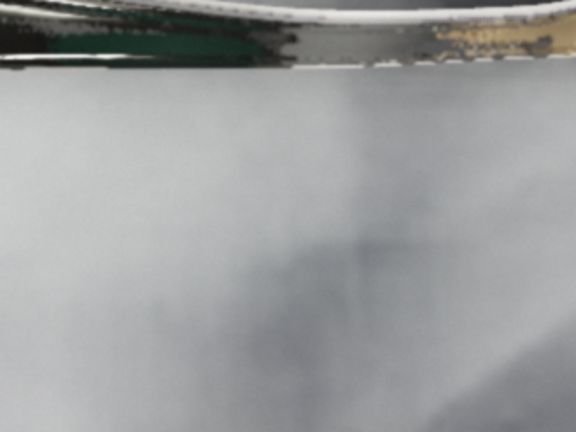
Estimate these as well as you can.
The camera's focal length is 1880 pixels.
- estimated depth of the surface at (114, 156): 0.212 m.
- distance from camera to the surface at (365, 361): 0.230 m.
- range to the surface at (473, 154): 0.215 m.
